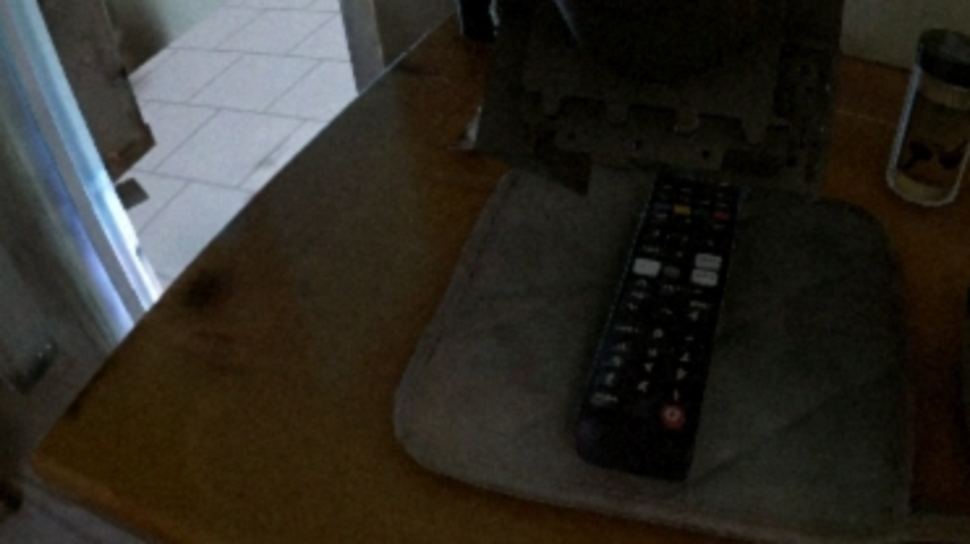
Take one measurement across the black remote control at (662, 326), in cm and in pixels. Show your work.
Actual size ≈ 4.2 cm
Opposite edges: (609, 315), (715, 337)
Size in pixels = √((715 - 609)² + (337 - 315)²) = 108 px
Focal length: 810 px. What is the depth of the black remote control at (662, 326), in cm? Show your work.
Depth = focal length × actual size / size in pixels = 810 × 4.2 / 108 = 31.5 cm
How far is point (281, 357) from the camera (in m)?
0.35
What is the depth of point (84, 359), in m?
1.52
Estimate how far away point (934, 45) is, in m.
0.36
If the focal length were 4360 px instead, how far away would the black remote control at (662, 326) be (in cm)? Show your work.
Depth = focal length × actual size / size in pixels = 4360 × 4.2 / 108 = 169.6 cm
